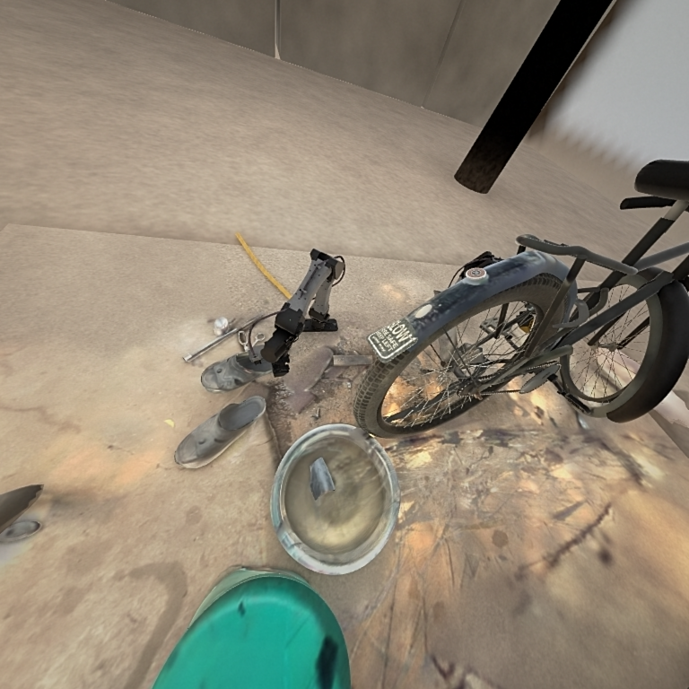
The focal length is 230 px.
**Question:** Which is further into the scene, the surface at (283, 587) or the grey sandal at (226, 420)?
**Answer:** The grey sandal at (226, 420) lies farther out.

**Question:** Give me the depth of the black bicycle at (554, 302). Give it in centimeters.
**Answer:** It's 51.7 cm away.

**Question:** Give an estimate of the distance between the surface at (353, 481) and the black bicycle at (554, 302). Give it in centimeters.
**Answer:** About 75.7 cm apart.

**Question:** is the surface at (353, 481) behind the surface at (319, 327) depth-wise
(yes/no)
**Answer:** No.

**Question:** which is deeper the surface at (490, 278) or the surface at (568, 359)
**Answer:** That's the surface at (568, 359).

